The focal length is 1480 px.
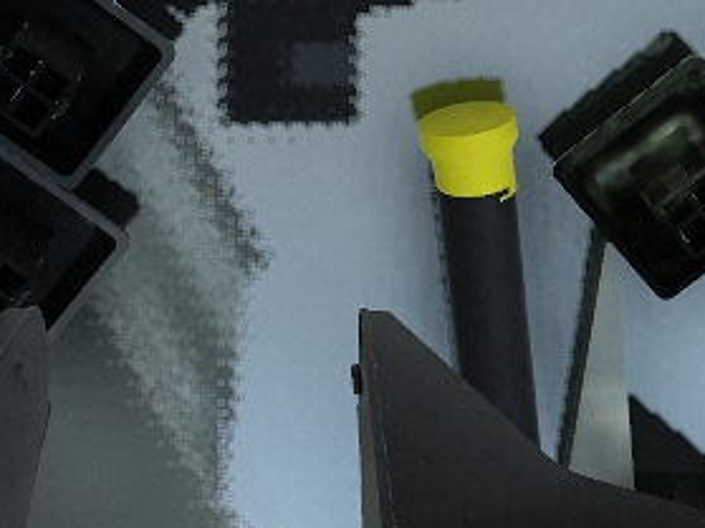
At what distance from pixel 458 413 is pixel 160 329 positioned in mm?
81

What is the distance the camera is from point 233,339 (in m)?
0.14

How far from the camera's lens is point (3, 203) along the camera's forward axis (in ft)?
0.44

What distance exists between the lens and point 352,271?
5.55 inches

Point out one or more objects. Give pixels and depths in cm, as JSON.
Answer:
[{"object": "yellow capped mini screwdriver", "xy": [473, 140], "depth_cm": 12.7}, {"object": "lone black keycap", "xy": [701, 173], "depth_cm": 12.5}]

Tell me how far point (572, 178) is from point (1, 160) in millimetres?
52

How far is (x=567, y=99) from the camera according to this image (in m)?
0.14

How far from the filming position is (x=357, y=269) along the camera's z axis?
0.463ft

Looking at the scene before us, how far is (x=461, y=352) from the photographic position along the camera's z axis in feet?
0.45

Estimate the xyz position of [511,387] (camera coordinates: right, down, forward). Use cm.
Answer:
(1.5, 1.1, 13.8)

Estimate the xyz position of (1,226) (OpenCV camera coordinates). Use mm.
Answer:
(-31, -3, 130)

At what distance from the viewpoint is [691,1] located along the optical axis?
13.2 centimetres

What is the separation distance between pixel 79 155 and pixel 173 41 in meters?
0.01

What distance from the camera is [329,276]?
141mm
